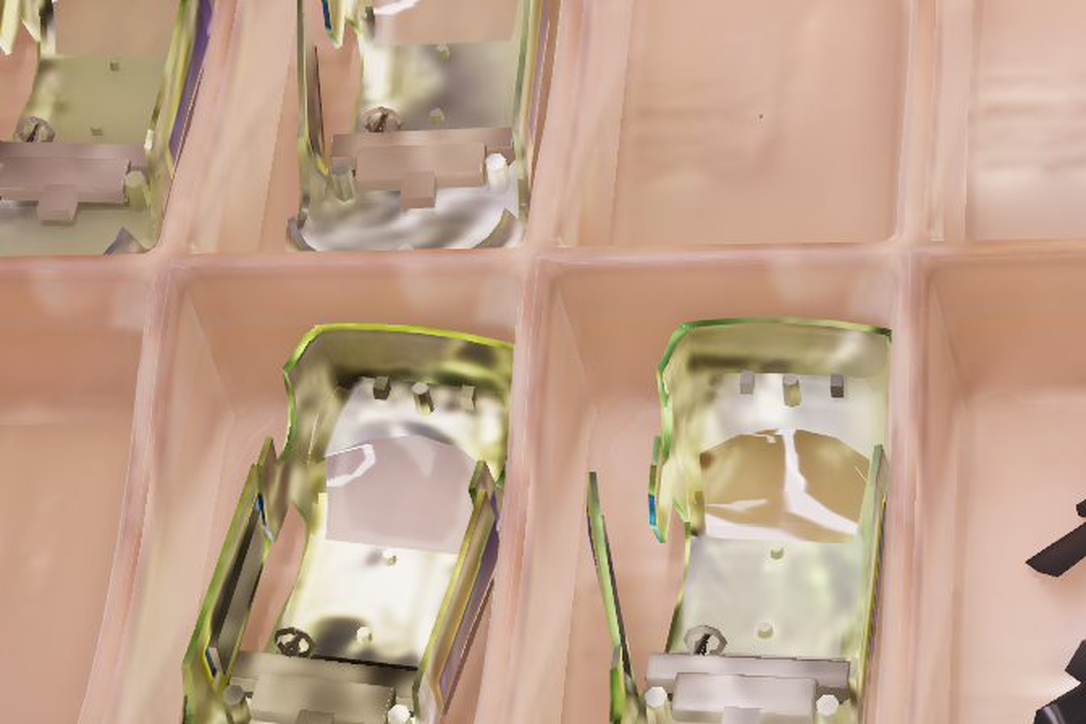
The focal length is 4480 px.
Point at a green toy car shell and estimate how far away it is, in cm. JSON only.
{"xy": [409, 537], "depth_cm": 94.4}
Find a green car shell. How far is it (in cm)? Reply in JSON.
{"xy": [779, 537], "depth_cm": 93.7}
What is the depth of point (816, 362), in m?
0.946
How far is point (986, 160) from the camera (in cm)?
100.2
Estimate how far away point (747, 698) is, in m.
0.894
